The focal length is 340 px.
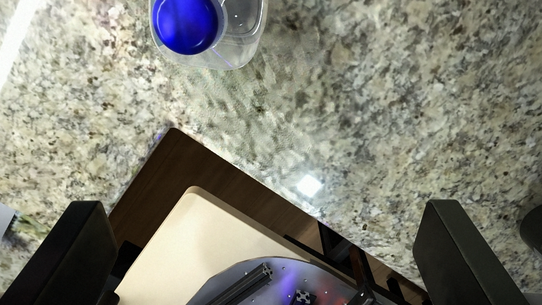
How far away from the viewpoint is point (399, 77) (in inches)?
13.21

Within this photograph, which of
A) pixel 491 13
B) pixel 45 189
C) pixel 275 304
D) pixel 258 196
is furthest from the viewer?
pixel 258 196

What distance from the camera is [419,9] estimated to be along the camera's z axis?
12.20 inches

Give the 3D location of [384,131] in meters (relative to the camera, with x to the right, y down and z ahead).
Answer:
(0.120, -0.022, 0.360)

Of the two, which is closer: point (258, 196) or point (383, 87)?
point (383, 87)

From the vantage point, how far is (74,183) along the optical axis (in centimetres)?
39.4

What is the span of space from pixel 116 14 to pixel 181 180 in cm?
110.5

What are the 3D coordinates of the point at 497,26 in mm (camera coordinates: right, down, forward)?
(209, -116, 314)

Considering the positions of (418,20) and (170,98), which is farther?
(170,98)

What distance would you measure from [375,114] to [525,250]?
0.270 metres

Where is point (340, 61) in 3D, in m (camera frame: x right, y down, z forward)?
(0.067, -0.088, 0.331)

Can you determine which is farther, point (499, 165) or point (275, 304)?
point (275, 304)

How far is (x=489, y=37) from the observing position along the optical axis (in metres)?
0.319

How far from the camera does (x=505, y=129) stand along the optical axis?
356mm

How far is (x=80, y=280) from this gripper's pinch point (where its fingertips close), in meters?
0.053

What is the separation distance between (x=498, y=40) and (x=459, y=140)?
0.102 m

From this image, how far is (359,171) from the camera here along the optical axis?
1.248 ft

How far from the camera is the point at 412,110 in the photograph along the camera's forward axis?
0.350 metres

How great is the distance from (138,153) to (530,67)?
1.338 feet

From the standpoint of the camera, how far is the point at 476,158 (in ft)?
1.216

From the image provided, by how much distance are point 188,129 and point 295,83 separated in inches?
4.83

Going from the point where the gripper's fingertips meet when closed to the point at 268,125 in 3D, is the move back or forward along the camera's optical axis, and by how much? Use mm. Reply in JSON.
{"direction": "forward", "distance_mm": 253}

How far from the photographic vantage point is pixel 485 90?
0.339 metres

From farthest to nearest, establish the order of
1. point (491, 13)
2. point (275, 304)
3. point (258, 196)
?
1. point (258, 196)
2. point (275, 304)
3. point (491, 13)

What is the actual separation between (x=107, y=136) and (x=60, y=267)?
0.328 meters

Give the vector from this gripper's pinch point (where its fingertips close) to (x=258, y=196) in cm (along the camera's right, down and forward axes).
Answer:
(-5.2, 16.7, 129.3)

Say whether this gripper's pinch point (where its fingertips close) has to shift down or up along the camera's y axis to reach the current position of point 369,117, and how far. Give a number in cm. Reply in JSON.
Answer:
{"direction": "up", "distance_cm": 4.9}
